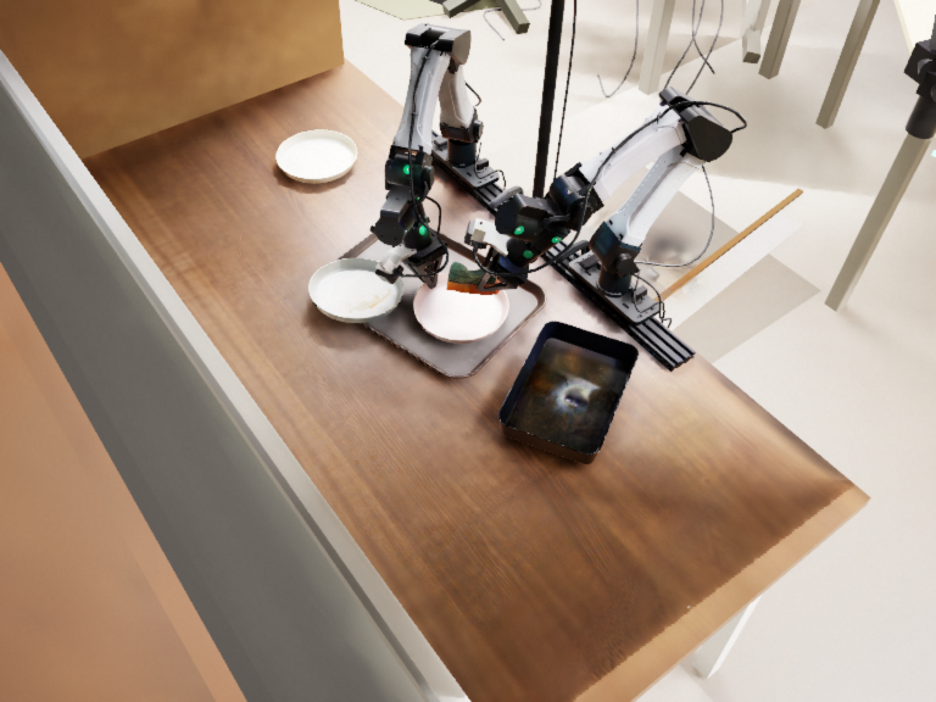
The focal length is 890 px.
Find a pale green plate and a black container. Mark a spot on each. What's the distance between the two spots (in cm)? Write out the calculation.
Pale green plate: at (346, 297), depth ≈ 173.9 cm
Black container: at (572, 374), depth ≈ 163.3 cm
Gap in the image plane ≈ 45.5 cm
Depth gap = 173.9 − 163.3 = 10.6 cm
Distance = √(gap in the image plane² + depth gap²) = √(45.5² + 10.6²) = 46.7 cm
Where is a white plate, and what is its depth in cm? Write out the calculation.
Pixel: (315, 157)
Edges: (275, 157), (357, 157)
Span in the image = 357 − 275 = 82 px
Physical span ≈ 18.6 cm
Distance = focal length × physical span / span in the image = 890 × 18.6 / 82 = 201.9 cm
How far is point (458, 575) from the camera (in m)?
1.371
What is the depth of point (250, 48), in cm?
212.4
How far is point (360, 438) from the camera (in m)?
1.539
